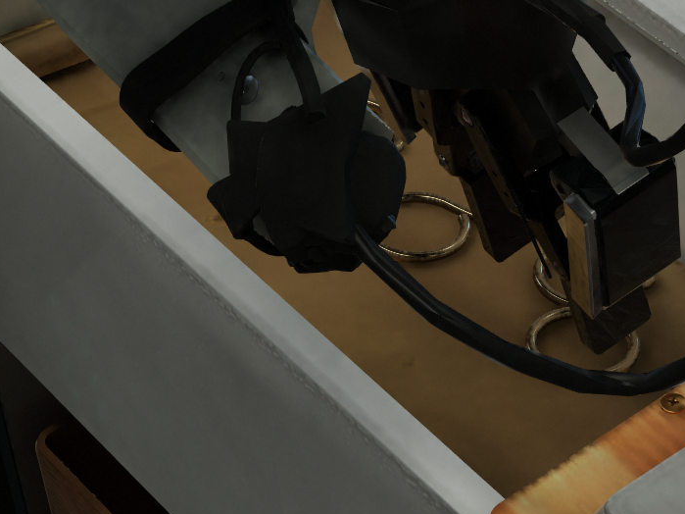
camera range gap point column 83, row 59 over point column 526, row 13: 259mm.
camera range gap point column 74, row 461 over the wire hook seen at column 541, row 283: 185mm.
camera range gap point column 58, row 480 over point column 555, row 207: 268mm.
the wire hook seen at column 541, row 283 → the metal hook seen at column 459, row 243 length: 33mm.
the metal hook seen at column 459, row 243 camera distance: 976mm.
